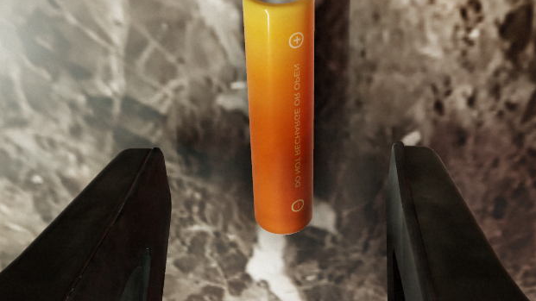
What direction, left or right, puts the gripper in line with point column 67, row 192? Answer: left
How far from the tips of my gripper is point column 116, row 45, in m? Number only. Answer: 0.032
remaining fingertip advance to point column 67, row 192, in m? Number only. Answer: 0.009
